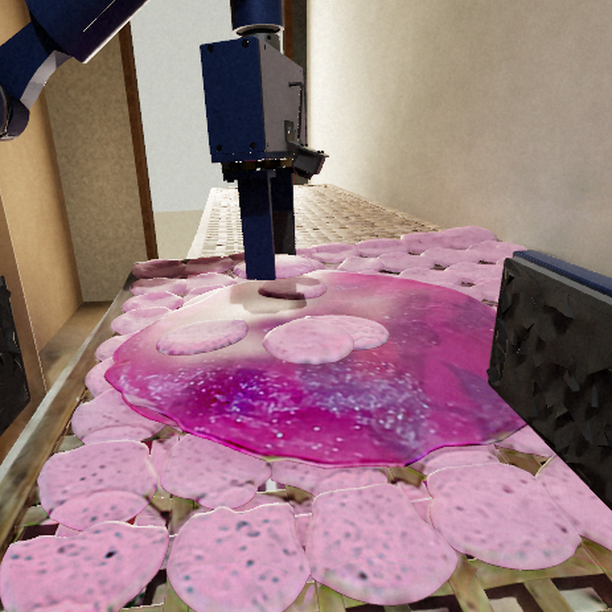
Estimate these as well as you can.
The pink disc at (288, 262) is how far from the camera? The camera is 45.2 cm from the pink disc at (288, 262).
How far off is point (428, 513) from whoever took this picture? 27.1 cm from the camera.
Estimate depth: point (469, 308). About 50.1 cm from the camera.
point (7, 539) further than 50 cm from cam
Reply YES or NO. NO.
